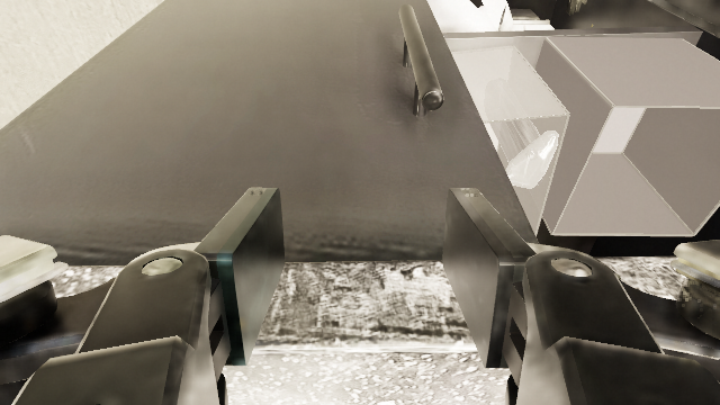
left/right + up/down from the gripper axis to pixel <334, 92> Answer: The sideways and vertical offset from the gripper's axis to pixel <334, 92> is 1.9 centimeters left and 1.5 centimeters up.
Sideways distance, fingertips to pixel <56, 189>? Answer: Measured sideways from the fingers, the position of pixel <56, 189> is 15.9 centimeters left.
Do we move right or left to line up with pixel <118, 182>? Answer: Pixel <118, 182> is positioned to the gripper's left.
Pixel <334, 92>: how far in front of the fingers, along the direction the hand points? Answer: Along the gripper's pointing direction, pixel <334, 92> lies ahead of the fingertips by 20.0 centimeters.
What is the projected distance from the fingertips to pixel <56, 189> along the approach direction? Answer: The fingertips would come level with pixel <56, 189> after a forward move of 10.5 centimeters.
How far does the arm still need to advance before the fingertips are even with pixel <118, 182>? Answer: In the pointing direction, the distance still to close between the jaws and pixel <118, 182> is 10.9 centimeters.
